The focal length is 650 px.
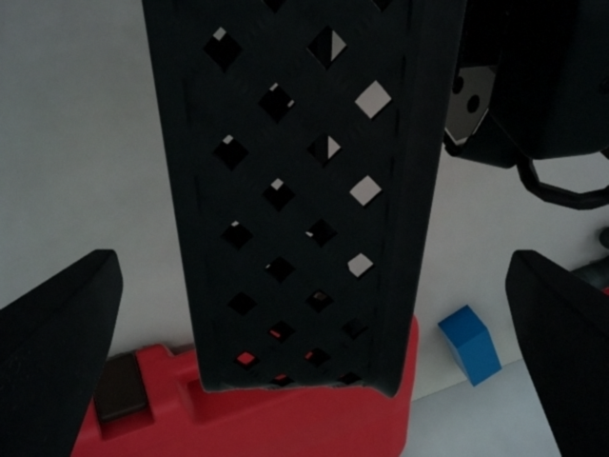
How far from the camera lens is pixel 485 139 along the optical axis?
28.9 centimetres

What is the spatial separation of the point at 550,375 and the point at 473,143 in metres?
0.188

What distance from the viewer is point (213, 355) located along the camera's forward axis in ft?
0.615

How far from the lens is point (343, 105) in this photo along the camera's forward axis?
138 millimetres

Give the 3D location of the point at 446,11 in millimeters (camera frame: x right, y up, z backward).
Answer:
(27, 41, -125)

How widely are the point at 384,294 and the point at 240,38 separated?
81 mm

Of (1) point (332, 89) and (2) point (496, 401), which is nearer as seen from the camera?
(1) point (332, 89)

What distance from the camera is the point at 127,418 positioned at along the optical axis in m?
0.459

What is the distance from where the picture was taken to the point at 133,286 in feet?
1.508

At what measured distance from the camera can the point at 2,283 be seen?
1.364 ft

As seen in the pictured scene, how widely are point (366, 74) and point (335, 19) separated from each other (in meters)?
0.014

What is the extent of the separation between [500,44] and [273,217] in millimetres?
137

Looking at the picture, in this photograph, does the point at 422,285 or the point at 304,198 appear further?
the point at 422,285

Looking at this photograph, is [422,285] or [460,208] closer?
[460,208]

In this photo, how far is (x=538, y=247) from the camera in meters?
0.627

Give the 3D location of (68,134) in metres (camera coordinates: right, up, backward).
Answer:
(-0.135, 0.054, -0.373)

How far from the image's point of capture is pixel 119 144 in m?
0.389
